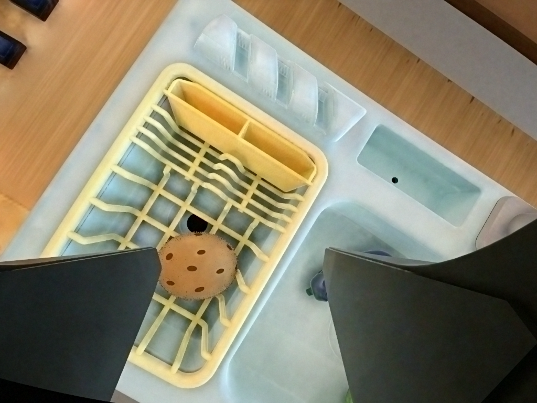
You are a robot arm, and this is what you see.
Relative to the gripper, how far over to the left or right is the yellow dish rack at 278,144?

Right 1.7 cm.

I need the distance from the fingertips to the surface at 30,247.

16.5 cm.

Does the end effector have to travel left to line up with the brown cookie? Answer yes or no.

Yes.

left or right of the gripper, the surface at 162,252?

Left.

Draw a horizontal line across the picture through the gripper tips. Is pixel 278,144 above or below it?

Above.

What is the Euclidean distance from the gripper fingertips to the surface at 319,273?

16.0 cm.

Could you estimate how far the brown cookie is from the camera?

23.4 cm.

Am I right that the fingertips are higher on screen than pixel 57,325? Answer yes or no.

Yes.

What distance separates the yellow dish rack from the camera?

22.7 cm.

